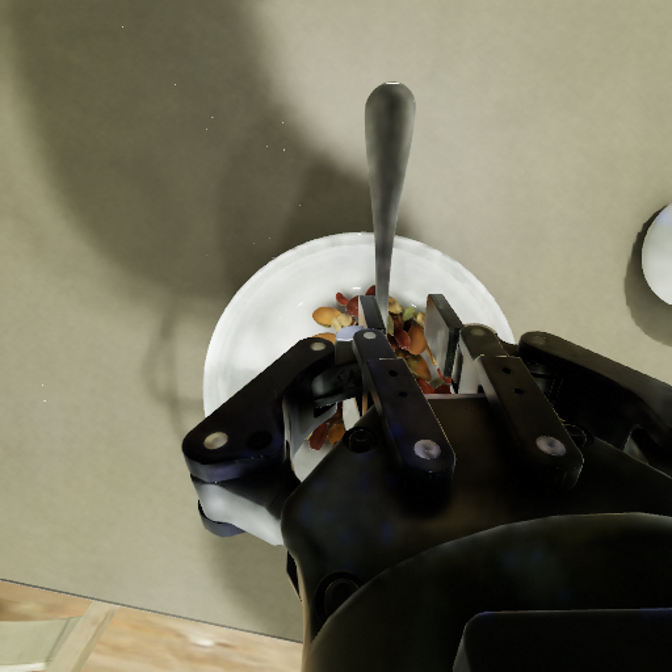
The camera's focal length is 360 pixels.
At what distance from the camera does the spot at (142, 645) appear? 1315 millimetres
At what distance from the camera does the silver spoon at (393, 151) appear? 154 millimetres
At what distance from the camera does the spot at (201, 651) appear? 1318 millimetres
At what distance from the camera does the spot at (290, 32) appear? 226 millimetres
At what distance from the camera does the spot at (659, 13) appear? 225 millimetres
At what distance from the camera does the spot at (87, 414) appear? 256 millimetres
